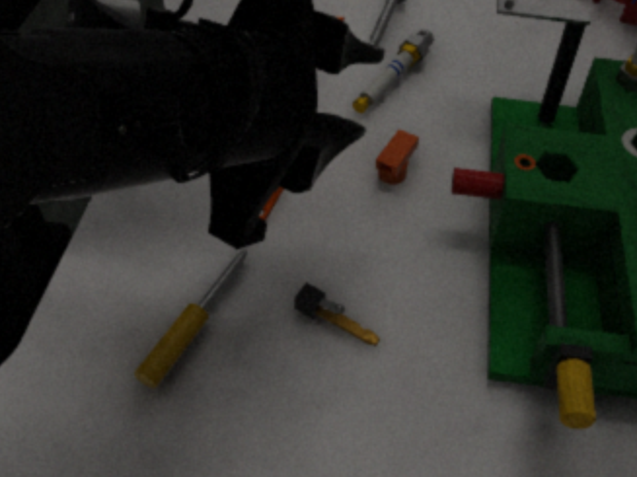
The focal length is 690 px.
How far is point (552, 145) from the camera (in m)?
0.462
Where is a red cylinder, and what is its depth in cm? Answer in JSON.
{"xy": [482, 183], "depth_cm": 44.3}
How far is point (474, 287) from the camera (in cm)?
45.4
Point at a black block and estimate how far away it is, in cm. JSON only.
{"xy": [330, 310], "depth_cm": 41.6}
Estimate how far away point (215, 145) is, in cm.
25.7
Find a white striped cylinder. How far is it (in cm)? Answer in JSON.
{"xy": [412, 57], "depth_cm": 59.3}
